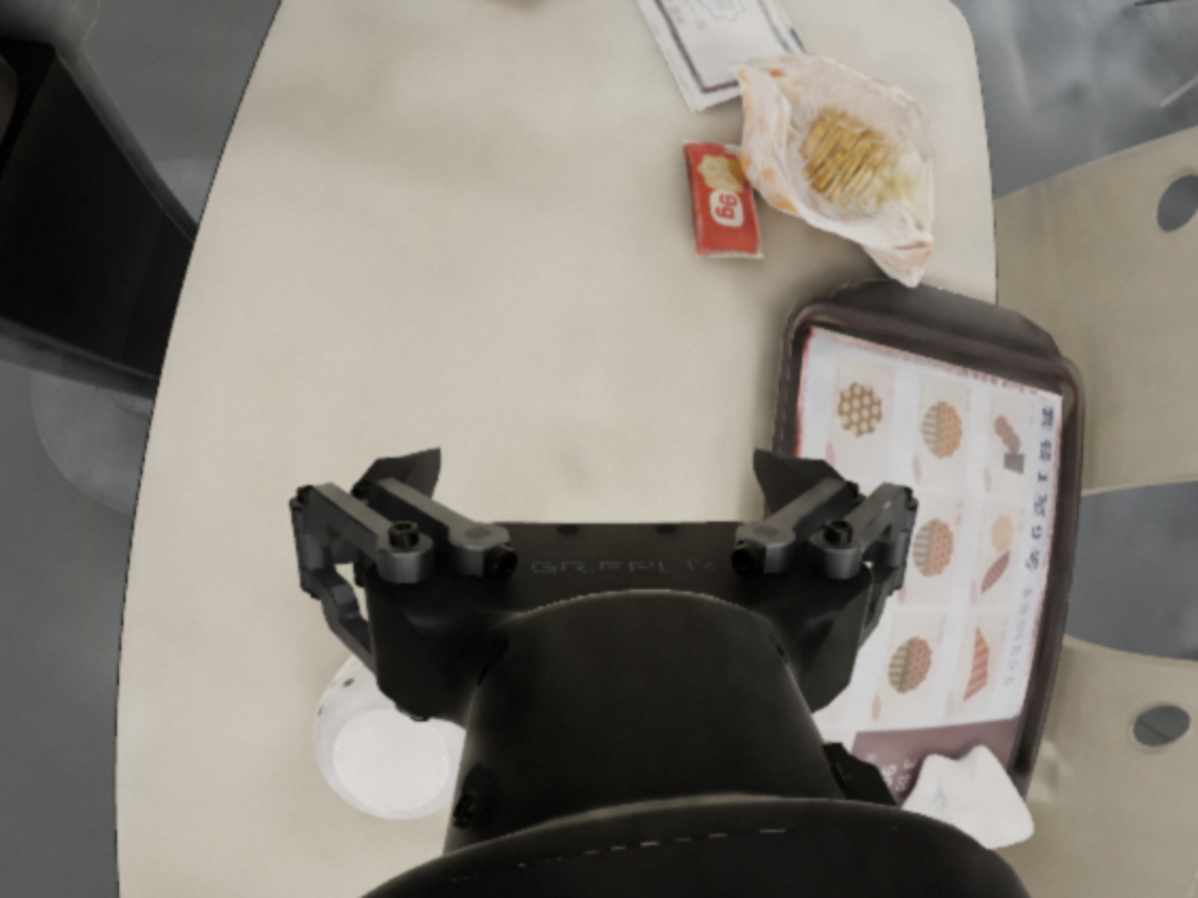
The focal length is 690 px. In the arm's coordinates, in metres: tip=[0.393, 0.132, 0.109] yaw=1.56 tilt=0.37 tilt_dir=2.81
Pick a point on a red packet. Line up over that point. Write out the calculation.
Red packet: pixel (737, 218)
Going straight down, the gripper lands at: (543, 457)
Offset right in the image ≈ 0.125 m
Offset up in the image ≈ 0.156 m
Image right, in the arm's axes = (cos(yaw), sin(yaw)) = (cos(1.56), sin(1.56)) = (0.011, 1.000)
Image up, in the arm's axes = (-sin(yaw), cos(yaw)) = (-1.000, 0.011)
Move = offset right × image right + offset up × image up = 0.125 × (0.011, 1.000) + 0.156 × (-1.000, 0.011) = (-0.155, 0.127) m
Target = tip + move = (0.393, 0.132) + (-0.155, 0.127) = (0.238, 0.259) m
Distance to move = √((-0.155)² + 0.127²) = 0.200 m
Lined up before the move (within 0.02 m)? 0.200 ≥ 0.02, so no
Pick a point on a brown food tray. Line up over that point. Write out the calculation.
Brown food tray: pixel (984, 341)
Going straight down, the gripper lands at: (543, 457)
Offset right in the image ≈ 0.321 m
Offset up in the image ≈ 0.078 m
Image right, in the arm's axes = (cos(yaw), sin(yaw)) = (cos(1.56), sin(1.56)) = (0.011, 1.000)
Image up, in the arm's axes = (-sin(yaw), cos(yaw)) = (-1.000, 0.011)
Move = offset right × image right + offset up × image up = 0.321 × (0.011, 1.000) + 0.078 × (-1.000, 0.011) = (-0.074, 0.322) m
Target = tip + move = (0.393, 0.132) + (-0.074, 0.322) = (0.319, 0.454) m
Distance to move = √((-0.074)² + 0.322²) = 0.330 m
Lined up before the move (within 0.02 m)? 0.330 ≥ 0.02, so no
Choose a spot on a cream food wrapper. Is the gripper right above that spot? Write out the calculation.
Cream food wrapper: pixel (867, 105)
Going straight down, the gripper lands at: (543, 457)
Offset right in the image ≈ 0.212 m
Offset up in the image ≈ 0.230 m
Image right, in the arm's axes = (cos(yaw), sin(yaw)) = (cos(1.56), sin(1.56)) = (0.011, 1.000)
Image up, in the arm's axes = (-sin(yaw), cos(yaw)) = (-1.000, 0.011)
Move = offset right × image right + offset up × image up = 0.212 × (0.011, 1.000) + 0.230 × (-1.000, 0.011) = (-0.228, 0.215) m
Target = tip + move = (0.393, 0.132) + (-0.228, 0.215) = (0.165, 0.347) m
Distance to move = √((-0.228)² + 0.215²) = 0.313 m
Lined up (within 0.02 m)? 0.313 ≥ 0.02, so no
